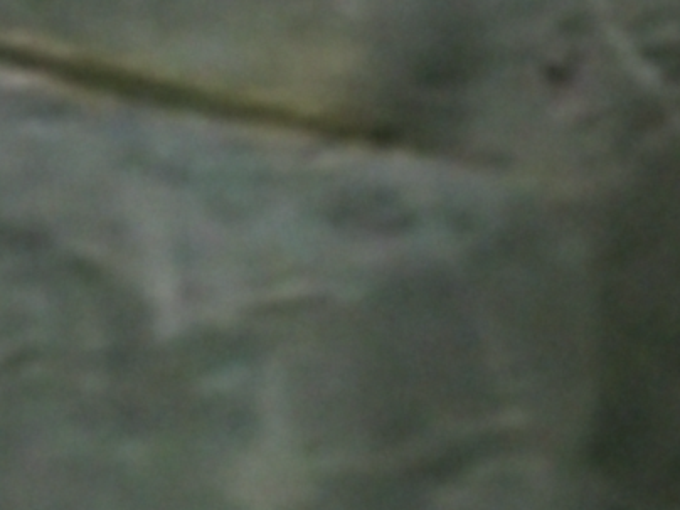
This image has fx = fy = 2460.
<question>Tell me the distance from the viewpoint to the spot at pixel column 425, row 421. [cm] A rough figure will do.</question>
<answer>16</answer>
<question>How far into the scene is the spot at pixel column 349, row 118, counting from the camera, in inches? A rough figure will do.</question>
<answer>6</answer>
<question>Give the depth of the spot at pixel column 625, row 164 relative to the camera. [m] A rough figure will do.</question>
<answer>0.16</answer>
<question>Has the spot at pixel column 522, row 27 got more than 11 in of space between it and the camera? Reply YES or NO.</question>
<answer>NO</answer>
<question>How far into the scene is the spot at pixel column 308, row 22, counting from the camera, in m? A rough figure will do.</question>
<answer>0.16</answer>
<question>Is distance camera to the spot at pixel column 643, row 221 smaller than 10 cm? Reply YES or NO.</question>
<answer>NO</answer>
